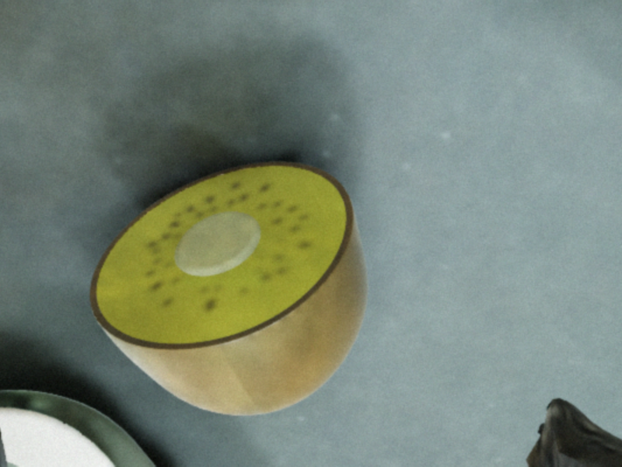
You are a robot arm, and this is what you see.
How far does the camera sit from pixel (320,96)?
~14.6 cm.
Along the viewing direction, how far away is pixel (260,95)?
~14.5 cm.
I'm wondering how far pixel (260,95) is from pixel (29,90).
~4.0 cm.
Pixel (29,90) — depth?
~14.3 cm.
